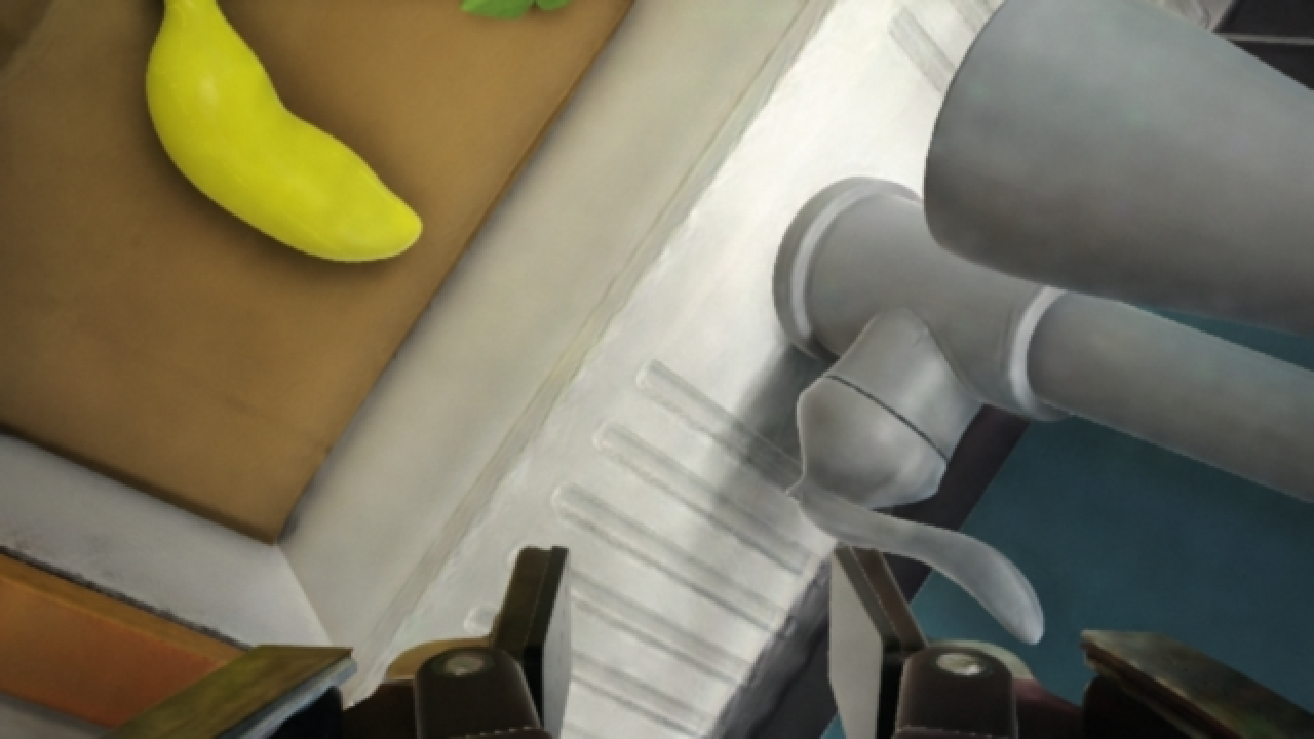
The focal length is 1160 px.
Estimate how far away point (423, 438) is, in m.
0.326
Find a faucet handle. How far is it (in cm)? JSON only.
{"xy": [873, 444], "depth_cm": 25.3}
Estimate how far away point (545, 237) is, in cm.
33.5
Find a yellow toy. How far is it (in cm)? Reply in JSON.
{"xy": [198, 83], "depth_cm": 26.9}
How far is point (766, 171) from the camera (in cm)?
28.8
